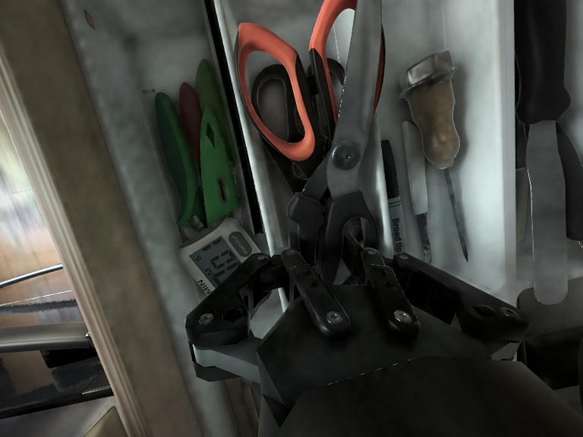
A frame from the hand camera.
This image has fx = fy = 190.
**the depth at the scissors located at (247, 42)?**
10.7 centimeters

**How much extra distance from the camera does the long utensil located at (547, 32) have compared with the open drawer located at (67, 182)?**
3.9 centimeters

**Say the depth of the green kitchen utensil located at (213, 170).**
16.8 centimeters

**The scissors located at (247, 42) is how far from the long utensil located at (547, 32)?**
22.2 centimeters

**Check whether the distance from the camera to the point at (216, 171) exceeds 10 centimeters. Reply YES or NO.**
YES

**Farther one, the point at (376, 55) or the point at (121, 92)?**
The point at (121, 92)

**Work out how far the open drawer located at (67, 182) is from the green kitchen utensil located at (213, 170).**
8.7 centimeters

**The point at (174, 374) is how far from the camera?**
14.9 centimeters

